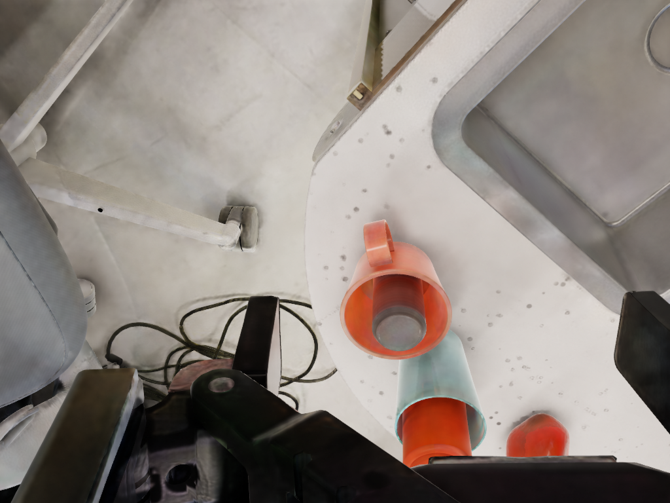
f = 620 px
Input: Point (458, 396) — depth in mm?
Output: Approx. 319 millimeters
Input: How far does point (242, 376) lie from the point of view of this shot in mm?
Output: Approx. 112 millimeters
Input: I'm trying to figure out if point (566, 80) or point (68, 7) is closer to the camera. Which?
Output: Point (566, 80)
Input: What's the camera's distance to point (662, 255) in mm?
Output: Approx. 368 millimeters
